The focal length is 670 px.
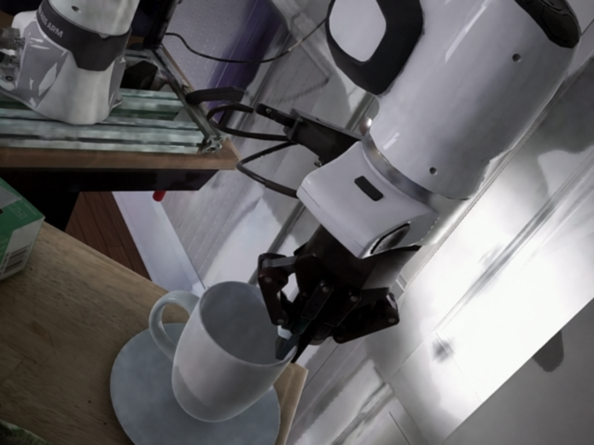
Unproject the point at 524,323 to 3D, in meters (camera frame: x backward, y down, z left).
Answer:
(-1.129, 0.170, -0.385)

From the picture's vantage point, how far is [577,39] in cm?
39.4

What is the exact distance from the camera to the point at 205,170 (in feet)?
3.753

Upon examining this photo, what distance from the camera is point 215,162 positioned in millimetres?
1144

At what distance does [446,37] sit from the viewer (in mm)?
400

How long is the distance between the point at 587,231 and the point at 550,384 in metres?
0.609

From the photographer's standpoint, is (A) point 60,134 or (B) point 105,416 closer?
(B) point 105,416

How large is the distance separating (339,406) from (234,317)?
2.989 feet

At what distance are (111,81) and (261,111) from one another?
0.513m

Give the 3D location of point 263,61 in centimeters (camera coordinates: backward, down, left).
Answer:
(-136.2, -32.9, 6.9)

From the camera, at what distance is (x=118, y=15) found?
88.2 centimetres

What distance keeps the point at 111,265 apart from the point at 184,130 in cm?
41.2

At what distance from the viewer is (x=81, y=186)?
1.022 m

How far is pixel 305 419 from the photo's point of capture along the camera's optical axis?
155.4cm

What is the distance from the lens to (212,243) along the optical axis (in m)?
1.861

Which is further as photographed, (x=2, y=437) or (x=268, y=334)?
(x=268, y=334)

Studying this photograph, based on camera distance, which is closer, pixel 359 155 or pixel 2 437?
pixel 359 155
